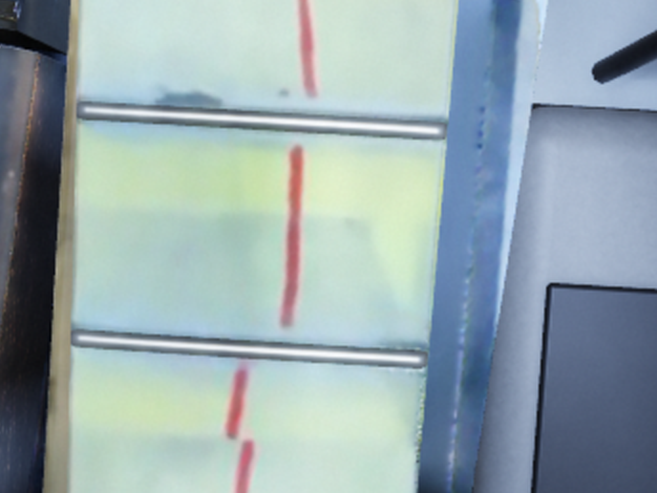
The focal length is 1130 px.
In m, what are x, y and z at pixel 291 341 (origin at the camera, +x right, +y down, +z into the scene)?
(-0.005, 0.012, 0.143)

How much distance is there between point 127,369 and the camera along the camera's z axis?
0.143m

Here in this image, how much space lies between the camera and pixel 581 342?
2.866 ft

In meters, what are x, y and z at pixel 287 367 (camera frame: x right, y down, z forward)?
(-0.005, 0.015, 0.143)

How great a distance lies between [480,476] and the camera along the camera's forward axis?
915 mm

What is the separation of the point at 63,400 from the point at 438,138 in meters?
0.092

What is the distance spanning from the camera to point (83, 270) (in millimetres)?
143

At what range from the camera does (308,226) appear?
0.466 ft

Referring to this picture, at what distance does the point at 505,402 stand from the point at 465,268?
2.211 feet

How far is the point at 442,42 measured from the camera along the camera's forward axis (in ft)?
0.461

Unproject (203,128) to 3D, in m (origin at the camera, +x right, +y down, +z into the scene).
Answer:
(-0.016, -0.015, 0.141)

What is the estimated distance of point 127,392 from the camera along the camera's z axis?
0.144 m

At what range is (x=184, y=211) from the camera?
0.465ft

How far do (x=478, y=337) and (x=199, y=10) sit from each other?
0.121 m

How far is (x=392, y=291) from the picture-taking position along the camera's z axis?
0.468ft
